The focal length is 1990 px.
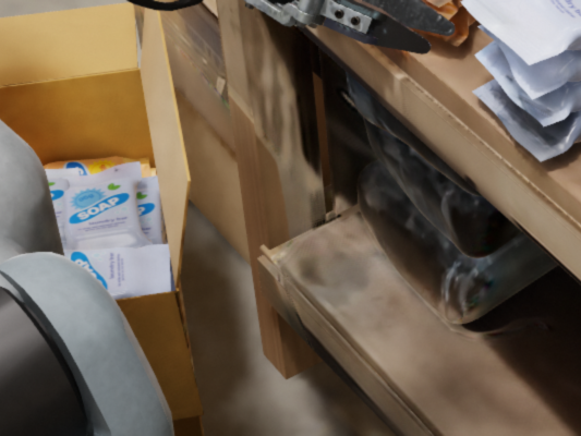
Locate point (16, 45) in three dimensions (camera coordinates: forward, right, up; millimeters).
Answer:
(2061, -282, 178)

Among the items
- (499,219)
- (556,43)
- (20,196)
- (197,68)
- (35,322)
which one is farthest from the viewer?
(197,68)

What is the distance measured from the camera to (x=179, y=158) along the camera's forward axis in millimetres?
1728

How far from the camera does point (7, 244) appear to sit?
1042mm

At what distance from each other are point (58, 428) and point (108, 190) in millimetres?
930

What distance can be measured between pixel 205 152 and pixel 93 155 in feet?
0.387

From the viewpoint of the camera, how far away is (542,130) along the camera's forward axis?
53.11 inches

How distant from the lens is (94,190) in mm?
1905

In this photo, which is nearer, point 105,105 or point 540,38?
point 540,38

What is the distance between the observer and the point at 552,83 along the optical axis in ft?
4.300

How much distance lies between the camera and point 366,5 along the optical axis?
1116 mm

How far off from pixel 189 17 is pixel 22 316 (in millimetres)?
1001

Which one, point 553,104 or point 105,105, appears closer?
point 553,104

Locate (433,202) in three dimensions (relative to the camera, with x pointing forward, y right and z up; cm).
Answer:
(173.1, 12.4, 1.4)

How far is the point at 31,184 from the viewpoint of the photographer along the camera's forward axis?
41.74 inches

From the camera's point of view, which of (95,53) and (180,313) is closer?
(180,313)

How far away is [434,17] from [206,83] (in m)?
0.793

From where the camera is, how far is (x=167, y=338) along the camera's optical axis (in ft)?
5.788

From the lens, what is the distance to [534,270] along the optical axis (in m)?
1.779

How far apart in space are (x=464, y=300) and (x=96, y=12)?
1.897ft

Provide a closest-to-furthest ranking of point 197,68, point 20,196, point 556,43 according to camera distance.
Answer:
point 20,196 → point 556,43 → point 197,68

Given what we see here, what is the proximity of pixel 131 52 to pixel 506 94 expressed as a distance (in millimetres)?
721

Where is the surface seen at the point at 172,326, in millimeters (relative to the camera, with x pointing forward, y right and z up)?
(1764, -104, -96)
